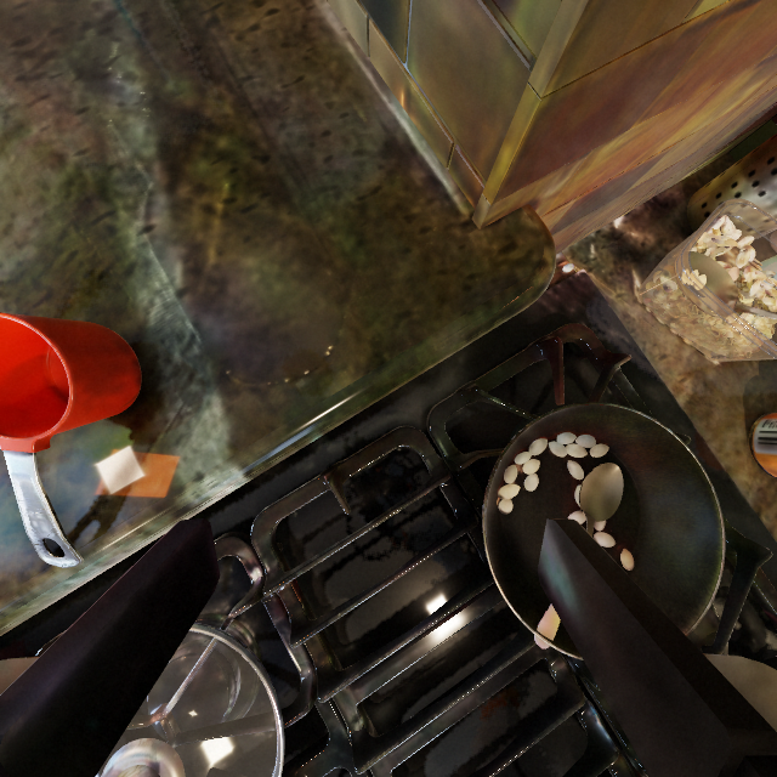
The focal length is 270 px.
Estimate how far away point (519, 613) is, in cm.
20.6
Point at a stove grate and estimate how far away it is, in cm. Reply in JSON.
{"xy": [521, 658], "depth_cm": 26.4}
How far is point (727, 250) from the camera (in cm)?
31.5
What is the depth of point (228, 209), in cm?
16.3
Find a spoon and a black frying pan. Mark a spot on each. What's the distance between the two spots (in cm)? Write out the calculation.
Spoon: pixel (607, 488), depth: about 25.2 cm
Black frying pan: pixel (675, 528), depth: about 24.0 cm
Gap across the image: about 6.0 cm
Depth gap = 25.2 - 24.0 = 1.2 cm
Straight-line distance = sqrt(gap across the image^2 + depth gap^2) = sqrt(6.0^2 + 1.2^2) = 6.1 cm
